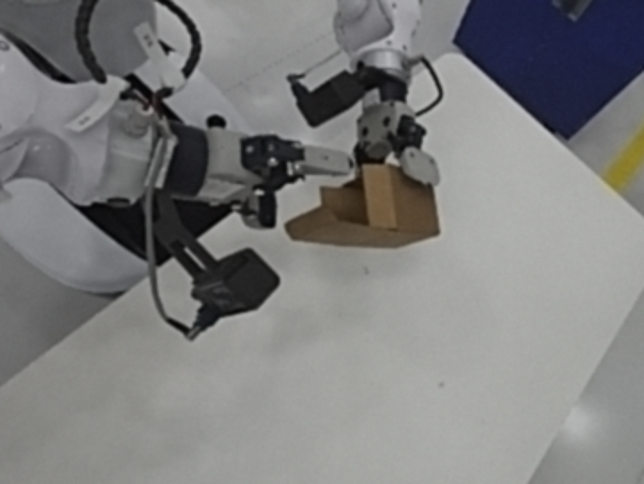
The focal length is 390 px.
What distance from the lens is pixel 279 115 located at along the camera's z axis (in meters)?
1.541

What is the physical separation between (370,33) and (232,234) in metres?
0.350

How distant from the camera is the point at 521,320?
0.595m

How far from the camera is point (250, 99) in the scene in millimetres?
1560

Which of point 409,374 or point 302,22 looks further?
point 302,22

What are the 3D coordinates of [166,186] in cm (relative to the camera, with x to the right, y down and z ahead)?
(-9.6, -3.8, 29.0)

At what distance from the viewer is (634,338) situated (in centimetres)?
127.2

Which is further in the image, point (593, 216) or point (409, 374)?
point (593, 216)

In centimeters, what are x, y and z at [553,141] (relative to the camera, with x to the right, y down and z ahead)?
(47.6, -20.5, 70.4)

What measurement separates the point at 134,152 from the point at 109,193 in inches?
1.30

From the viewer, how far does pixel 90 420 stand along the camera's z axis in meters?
0.563

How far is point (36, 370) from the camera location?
1.909 feet

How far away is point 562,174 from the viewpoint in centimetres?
68.1

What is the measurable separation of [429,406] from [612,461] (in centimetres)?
112.3

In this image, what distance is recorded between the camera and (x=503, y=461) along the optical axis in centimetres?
53.4

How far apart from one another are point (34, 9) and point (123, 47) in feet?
0.393

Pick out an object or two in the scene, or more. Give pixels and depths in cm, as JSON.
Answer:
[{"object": "brown cardboard carton", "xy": [391, 200], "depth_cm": 40.7}]

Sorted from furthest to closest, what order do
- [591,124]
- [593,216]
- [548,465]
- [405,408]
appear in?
[591,124] → [548,465] → [593,216] → [405,408]
